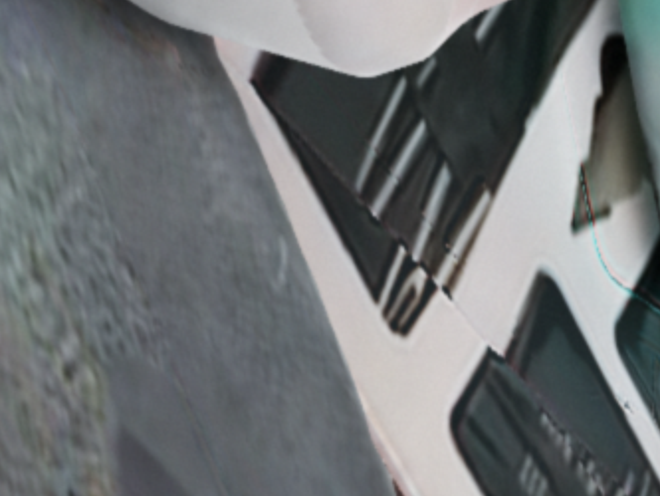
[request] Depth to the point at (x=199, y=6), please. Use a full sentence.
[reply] Relative to the camera, the point at (x=199, y=6) sits at a depth of 363 mm.
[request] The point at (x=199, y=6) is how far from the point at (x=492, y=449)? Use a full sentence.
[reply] Going straight from the point at (x=492, y=449) to the point at (x=199, y=6) covers 123 mm.
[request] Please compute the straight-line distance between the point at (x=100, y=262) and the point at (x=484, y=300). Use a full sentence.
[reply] The real-world distance between the point at (x=100, y=262) and the point at (x=484, y=300) is approximately 151 mm.
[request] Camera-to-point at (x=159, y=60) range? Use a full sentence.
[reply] Measured from the camera, the point at (x=159, y=60) is 376 mm away.
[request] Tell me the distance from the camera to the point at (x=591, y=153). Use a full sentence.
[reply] The distance from the camera to the point at (x=591, y=153) is 522 mm.
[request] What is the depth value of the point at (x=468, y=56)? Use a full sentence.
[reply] From the lens, the point at (x=468, y=56) is about 499 mm away.
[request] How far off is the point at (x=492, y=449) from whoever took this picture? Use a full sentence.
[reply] The distance between the camera and the point at (x=492, y=449) comes out to 473 mm.
